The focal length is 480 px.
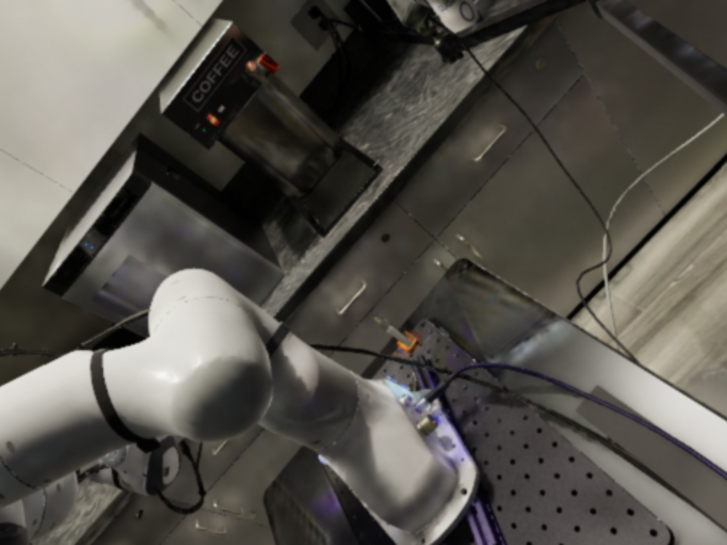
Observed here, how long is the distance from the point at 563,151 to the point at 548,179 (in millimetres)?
74

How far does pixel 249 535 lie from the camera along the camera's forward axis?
56.12 inches

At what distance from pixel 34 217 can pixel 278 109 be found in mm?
621

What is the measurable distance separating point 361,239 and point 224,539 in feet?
3.26

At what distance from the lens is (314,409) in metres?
0.55

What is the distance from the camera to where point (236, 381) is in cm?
41.1

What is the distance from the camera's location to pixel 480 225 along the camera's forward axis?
1226 mm

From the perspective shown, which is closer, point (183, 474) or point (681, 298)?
point (183, 474)

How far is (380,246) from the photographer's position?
113.9 centimetres

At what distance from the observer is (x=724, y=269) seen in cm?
130.8

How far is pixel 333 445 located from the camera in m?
0.58

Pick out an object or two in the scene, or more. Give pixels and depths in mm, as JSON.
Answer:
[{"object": "coffee machine", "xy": [205, 96], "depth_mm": 894}, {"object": "drawer", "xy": [434, 207], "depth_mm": 1147}]

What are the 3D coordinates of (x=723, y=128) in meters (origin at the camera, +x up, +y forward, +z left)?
(0.411, 1.402, -1.025)

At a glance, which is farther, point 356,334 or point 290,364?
point 356,334

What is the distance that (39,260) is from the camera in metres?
1.44

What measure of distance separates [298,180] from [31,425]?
922mm

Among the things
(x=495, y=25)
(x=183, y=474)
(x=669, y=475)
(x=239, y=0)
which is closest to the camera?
(x=669, y=475)

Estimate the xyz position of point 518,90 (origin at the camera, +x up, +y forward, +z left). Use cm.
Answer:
(41.1, 109.3, -34.9)
